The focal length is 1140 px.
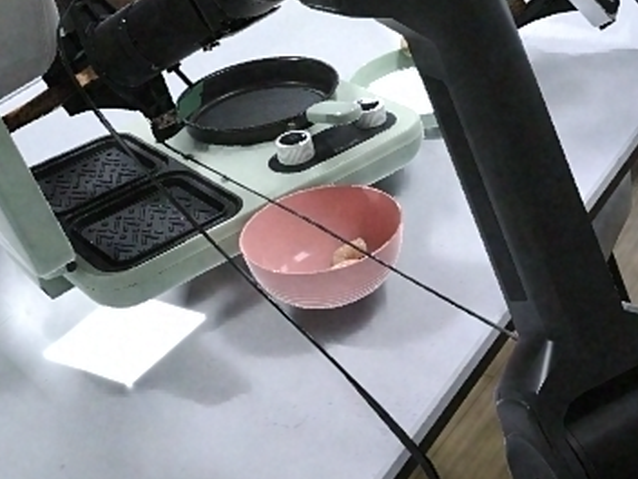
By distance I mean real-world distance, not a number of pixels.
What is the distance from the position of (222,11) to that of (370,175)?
10.65 inches

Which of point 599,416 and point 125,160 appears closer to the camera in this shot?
point 599,416

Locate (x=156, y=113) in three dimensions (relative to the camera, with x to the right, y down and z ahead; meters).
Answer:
(-0.131, -0.102, 0.919)

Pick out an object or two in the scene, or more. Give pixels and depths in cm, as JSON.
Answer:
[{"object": "light green breakfast machine", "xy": [62, 215], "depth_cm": 100.6}, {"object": "black round frying pan", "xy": [270, 98], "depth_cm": 115.3}]

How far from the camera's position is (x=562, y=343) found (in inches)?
20.30

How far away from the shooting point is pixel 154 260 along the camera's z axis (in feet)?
2.983

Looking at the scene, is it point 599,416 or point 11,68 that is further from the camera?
point 11,68

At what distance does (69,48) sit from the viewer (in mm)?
902

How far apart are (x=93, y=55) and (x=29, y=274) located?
206 millimetres

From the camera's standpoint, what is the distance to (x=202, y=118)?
3.744 ft

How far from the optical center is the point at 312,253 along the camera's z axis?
37.80 inches

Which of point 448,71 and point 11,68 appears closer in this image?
point 448,71

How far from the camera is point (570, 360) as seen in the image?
51.3cm

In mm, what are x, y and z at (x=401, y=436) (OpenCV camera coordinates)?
(49, 117, 686)

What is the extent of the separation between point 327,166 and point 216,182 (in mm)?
99

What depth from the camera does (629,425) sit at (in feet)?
1.688

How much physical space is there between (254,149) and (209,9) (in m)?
0.260

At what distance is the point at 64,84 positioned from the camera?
3.131ft
